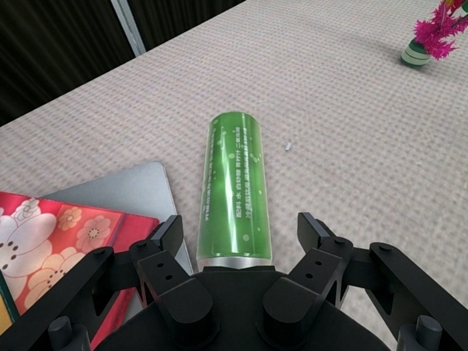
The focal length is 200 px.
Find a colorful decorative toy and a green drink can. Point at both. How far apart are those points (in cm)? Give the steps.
Colorful decorative toy: at (421, 48), depth ≈ 28.7 cm
Green drink can: at (231, 170), depth ≈ 15.3 cm
Offset across the image ≈ 33.0 cm
Depth offset = 28.7 - 15.3 = 13.4 cm
Straight-line distance = sqrt(offset across the image^2 + depth offset^2) = sqrt(33.0^2 + 13.4^2) = 35.6 cm
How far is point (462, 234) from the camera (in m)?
0.179
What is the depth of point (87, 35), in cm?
64.2
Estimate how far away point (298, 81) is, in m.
0.298
